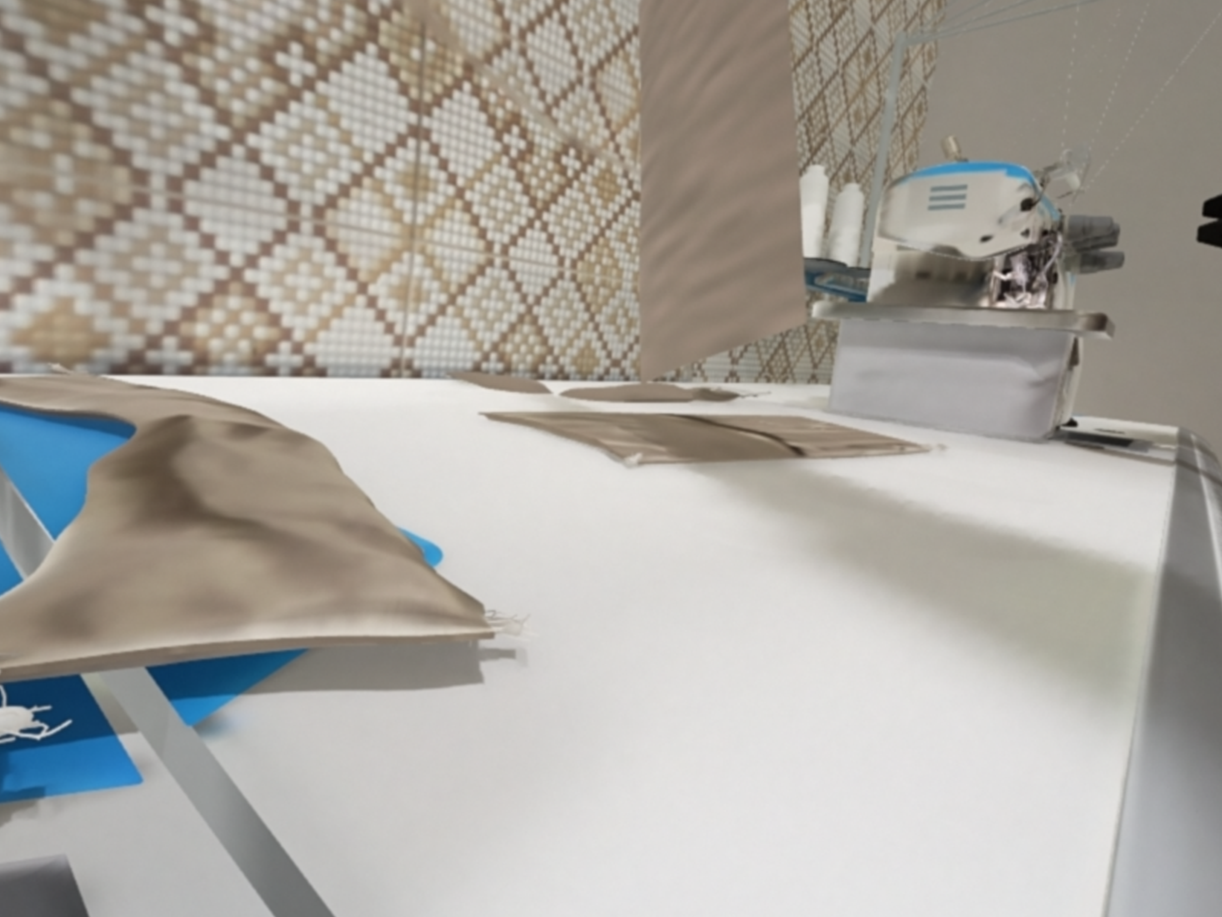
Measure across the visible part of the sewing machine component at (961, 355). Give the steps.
Actual span ≈ 10.2 cm
Opposite edges: (959, 428), (964, 305)
Span in the image = √((964 - 959)² + (428 - 305)²) = 123 px
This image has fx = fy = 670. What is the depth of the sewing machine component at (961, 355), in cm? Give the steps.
Depth = focal length × actual span / span in the image = 670 × 10.2 / 123 = 55.6 cm
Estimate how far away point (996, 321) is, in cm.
53.1
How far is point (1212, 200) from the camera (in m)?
0.569
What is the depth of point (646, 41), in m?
0.336
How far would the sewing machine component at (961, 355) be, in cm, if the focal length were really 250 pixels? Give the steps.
Depth = focal length × actual span / span in the image = 250 × 10.2 / 123 = 20.7 cm
